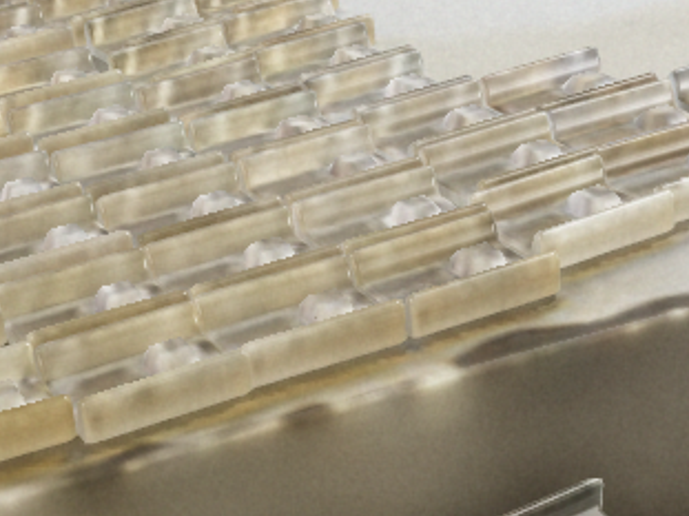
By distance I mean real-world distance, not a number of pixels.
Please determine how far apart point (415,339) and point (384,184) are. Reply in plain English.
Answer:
Best guess: 27 mm.
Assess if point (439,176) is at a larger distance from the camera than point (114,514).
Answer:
Yes
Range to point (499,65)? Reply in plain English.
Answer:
Looks like 243 mm.
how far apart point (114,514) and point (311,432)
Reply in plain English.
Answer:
It comes to 18 mm.
